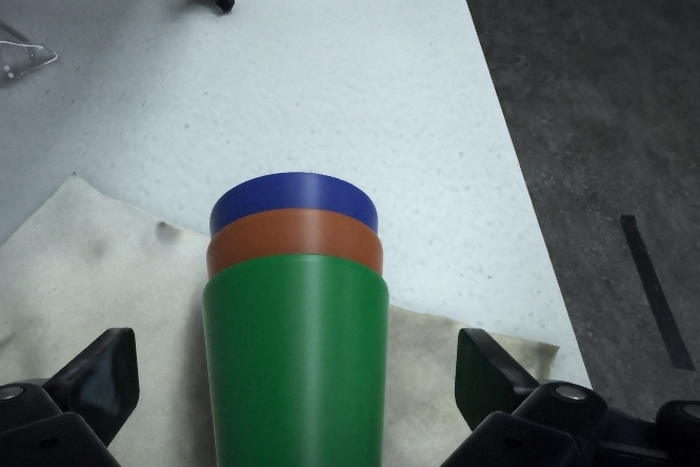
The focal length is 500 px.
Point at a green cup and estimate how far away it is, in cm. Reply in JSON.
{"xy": [282, 412], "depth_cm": 15.7}
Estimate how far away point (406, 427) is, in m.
0.214
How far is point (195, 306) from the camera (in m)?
0.254
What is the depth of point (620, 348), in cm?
120.9
